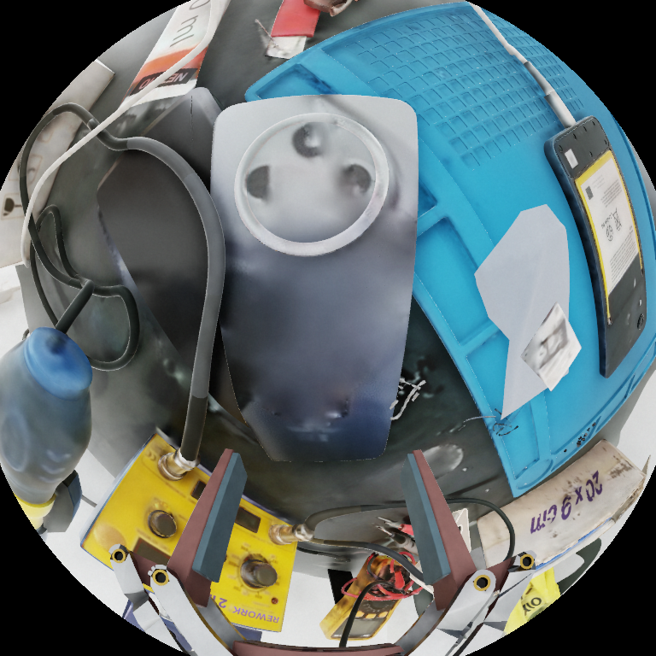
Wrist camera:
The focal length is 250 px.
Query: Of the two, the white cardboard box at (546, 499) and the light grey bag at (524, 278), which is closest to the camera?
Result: The light grey bag sits closer.
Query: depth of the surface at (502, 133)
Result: It's 6.5 centimetres away.
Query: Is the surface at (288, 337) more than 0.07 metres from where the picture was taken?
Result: Yes
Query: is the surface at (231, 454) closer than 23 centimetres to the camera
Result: Yes
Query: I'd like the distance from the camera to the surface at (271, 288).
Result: Depth: 8.9 centimetres.
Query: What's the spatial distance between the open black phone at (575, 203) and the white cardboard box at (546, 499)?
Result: I'd say 25.9 centimetres.
